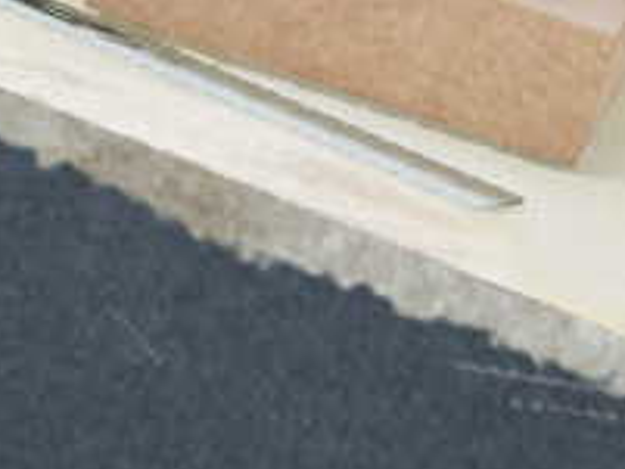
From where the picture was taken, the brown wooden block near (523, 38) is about 1.35 m away.
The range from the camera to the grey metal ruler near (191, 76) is 1.33 m.
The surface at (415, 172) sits 1.31 m from the camera.
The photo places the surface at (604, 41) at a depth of 1.34 m.
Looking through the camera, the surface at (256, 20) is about 1.35 m away.
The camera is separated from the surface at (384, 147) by 1.32 m.
